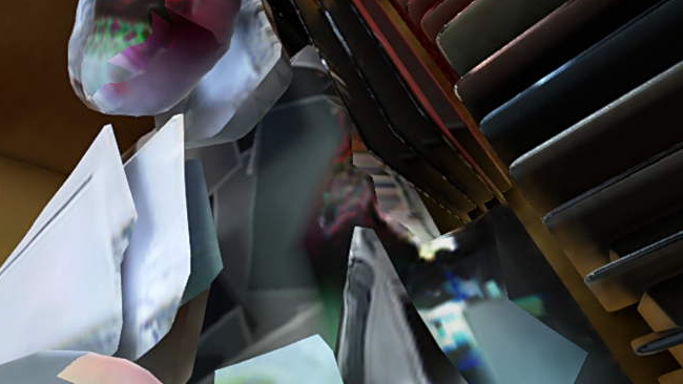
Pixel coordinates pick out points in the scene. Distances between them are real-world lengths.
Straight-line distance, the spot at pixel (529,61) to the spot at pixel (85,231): 6.1 inches.
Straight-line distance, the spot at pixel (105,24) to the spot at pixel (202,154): 4.4 inches.
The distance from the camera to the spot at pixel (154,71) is 5.8 inches.
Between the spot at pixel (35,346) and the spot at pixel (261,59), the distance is 5.6 inches.
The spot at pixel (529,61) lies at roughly 4.5 inches from the camera.
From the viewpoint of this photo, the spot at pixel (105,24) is 5.6 inches away.
